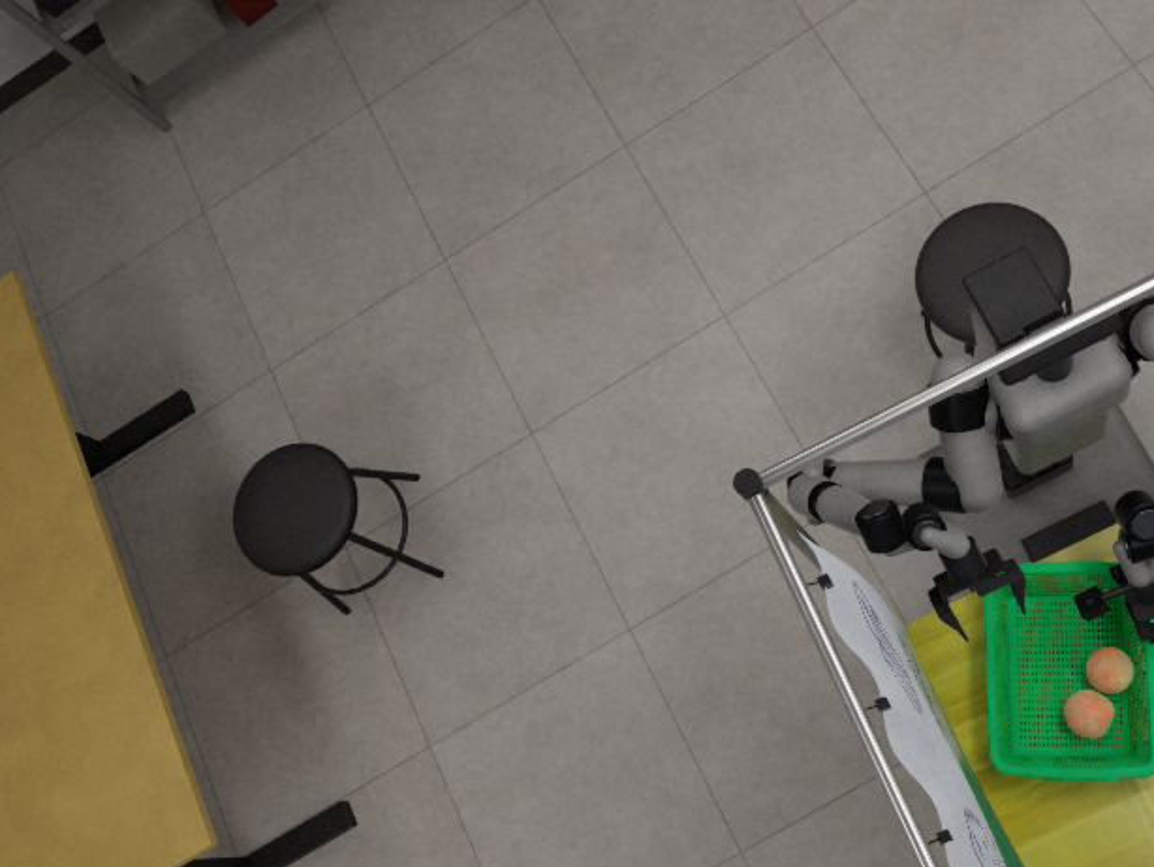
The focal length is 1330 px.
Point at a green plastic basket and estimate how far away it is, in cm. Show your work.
Position in the image: (1153, 756)
Opposite edges: (1068, 562), (1076, 780)
Apparent size = √((1076 − 1068)² + (780 − 562)²) = 218 px
Actual size ≈ 35.8 cm
Depth = focal length × actual size ÷ apparent size = 1330 × 35.8 ÷ 218 = 218.4 cm
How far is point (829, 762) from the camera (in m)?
3.099
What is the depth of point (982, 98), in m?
3.423
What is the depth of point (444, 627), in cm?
345.6
